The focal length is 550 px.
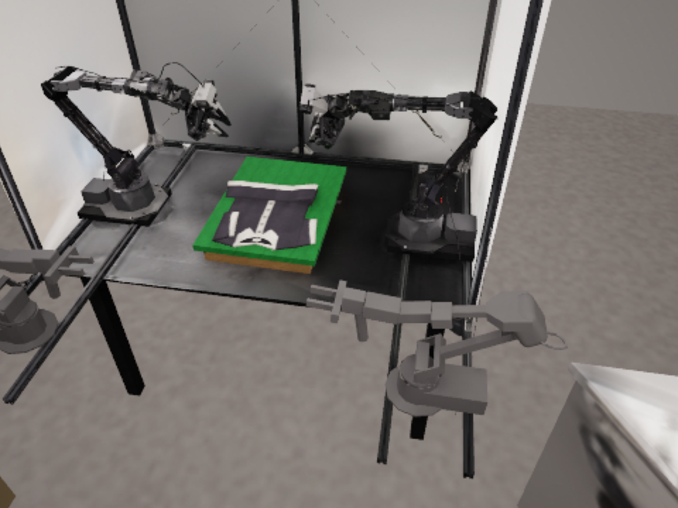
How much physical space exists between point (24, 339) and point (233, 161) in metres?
0.979

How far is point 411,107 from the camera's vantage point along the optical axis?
4.643ft

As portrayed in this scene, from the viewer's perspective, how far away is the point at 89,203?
1784 millimetres

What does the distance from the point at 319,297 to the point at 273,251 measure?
0.186 m

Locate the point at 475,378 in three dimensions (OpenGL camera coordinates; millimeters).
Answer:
(306, -280, -1238)

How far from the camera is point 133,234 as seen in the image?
1.723 m

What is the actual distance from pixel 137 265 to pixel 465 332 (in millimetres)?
954

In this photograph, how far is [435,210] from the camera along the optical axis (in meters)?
1.628

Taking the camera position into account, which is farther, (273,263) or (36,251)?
(273,263)

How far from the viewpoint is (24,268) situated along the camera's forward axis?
1210 mm

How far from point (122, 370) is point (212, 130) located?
1013mm

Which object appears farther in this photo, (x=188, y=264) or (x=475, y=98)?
(x=188, y=264)

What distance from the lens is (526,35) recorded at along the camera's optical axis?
962 millimetres

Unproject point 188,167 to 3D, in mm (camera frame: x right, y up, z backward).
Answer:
(-555, 321, -2037)

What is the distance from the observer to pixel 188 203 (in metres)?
1.861

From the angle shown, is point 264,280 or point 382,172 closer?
point 264,280

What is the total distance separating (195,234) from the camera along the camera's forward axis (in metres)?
1.735
